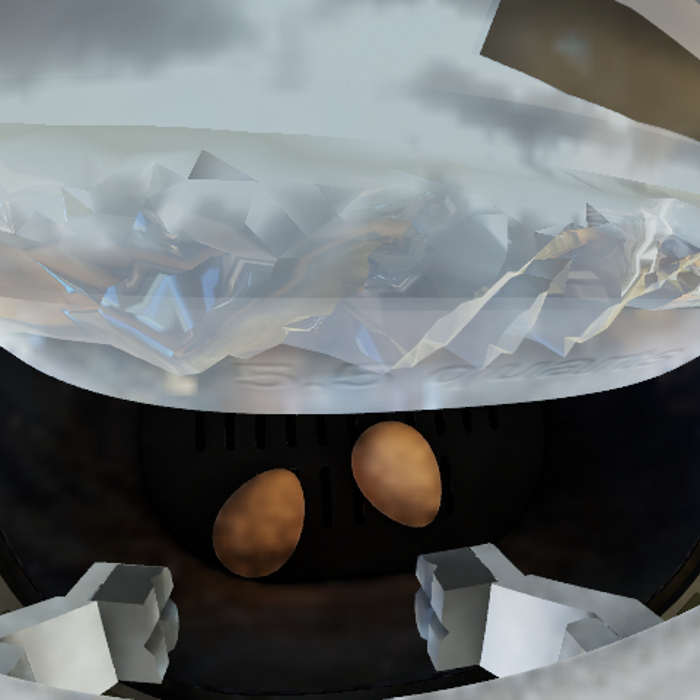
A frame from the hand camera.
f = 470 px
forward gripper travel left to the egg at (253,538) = 3.5 in
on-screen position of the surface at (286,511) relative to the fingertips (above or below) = above
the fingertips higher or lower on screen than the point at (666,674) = higher
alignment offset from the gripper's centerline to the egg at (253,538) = left 0.6 in and down 1.1 in
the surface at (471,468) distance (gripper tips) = 6.3 in
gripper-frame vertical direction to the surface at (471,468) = down
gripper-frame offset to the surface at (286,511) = left 0.1 in, down 0.8 in and forward 3.9 in
